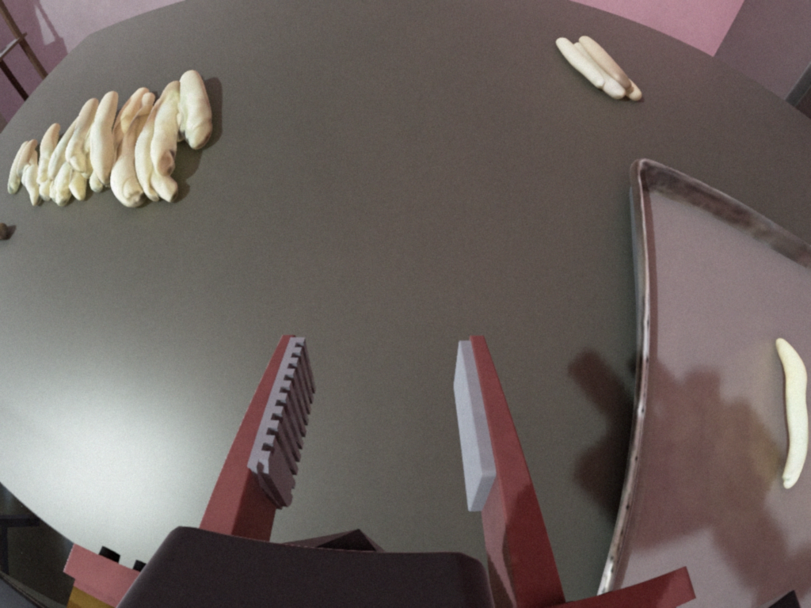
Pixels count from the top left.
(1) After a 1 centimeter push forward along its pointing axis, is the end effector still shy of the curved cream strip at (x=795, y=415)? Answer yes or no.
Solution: yes
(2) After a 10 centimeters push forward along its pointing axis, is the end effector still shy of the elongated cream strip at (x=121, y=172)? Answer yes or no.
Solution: yes
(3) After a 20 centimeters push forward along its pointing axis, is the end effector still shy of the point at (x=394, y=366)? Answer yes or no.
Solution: no
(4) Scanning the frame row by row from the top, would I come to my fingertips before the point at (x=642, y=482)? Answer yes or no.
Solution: yes
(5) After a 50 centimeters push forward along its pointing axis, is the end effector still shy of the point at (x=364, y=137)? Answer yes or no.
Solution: no
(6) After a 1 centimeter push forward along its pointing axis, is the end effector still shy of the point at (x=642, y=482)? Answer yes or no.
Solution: yes
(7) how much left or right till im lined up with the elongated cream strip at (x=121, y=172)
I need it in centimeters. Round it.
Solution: left 29 centimeters
